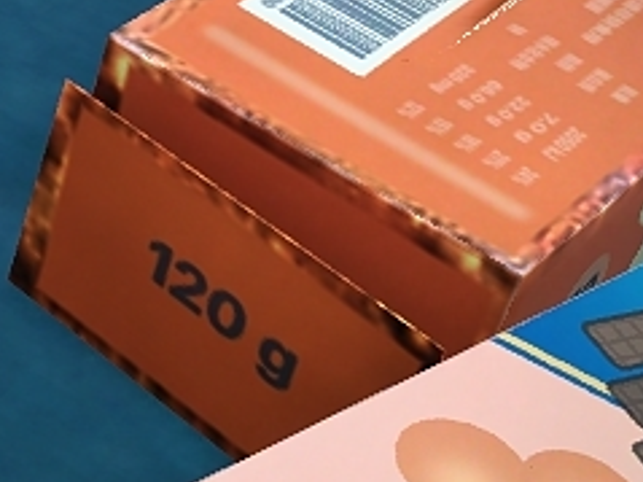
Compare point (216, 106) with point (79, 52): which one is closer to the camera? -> point (216, 106)
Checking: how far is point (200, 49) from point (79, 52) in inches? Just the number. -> 3.2
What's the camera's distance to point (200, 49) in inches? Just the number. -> 22.0
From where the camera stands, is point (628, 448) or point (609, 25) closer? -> point (628, 448)
